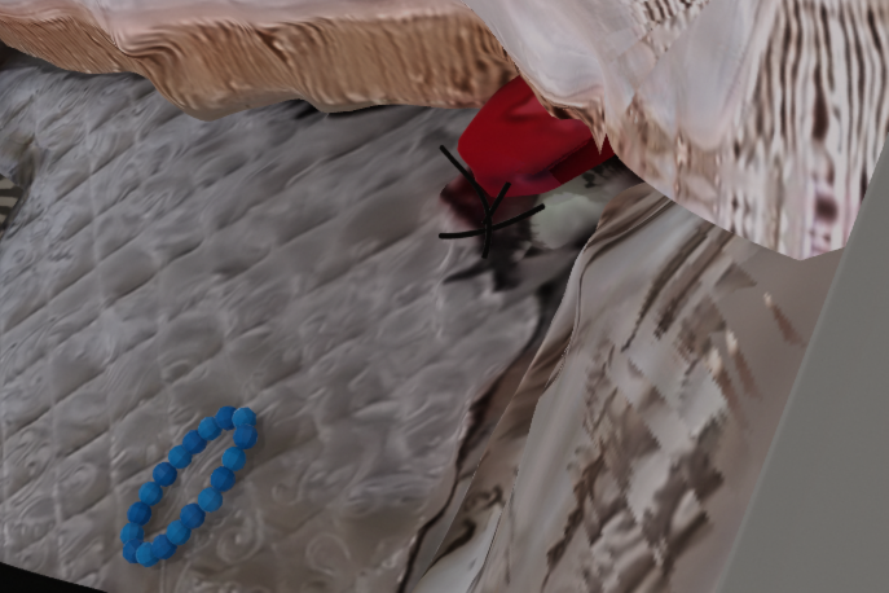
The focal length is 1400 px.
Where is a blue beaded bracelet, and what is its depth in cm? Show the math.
Position in the image: (139, 553)
Edge pixels: (123, 556), (254, 414)
Apparent size = √((254 − 123)² + (556 − 414)²) = 193 px
Physical size ≈ 8.1 cm
Depth = focal length × physical size ÷ apparent size = 1400 × 8.1 ÷ 193 = 58.8 cm
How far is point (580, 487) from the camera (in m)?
0.41
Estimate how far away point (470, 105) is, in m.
0.59
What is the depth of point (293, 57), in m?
0.61
